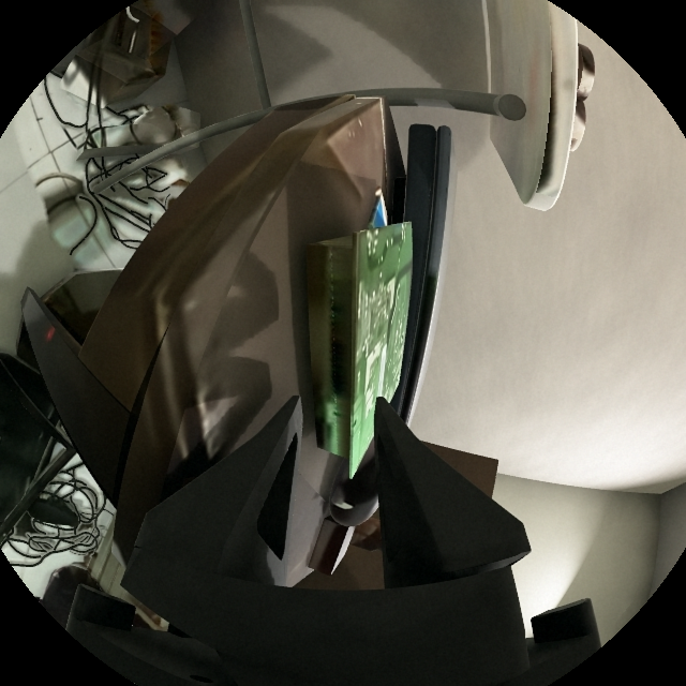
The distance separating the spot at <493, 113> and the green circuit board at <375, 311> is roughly 197 mm.
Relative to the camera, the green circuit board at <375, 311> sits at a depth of 127 mm.
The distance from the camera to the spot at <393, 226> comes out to 130 mm.
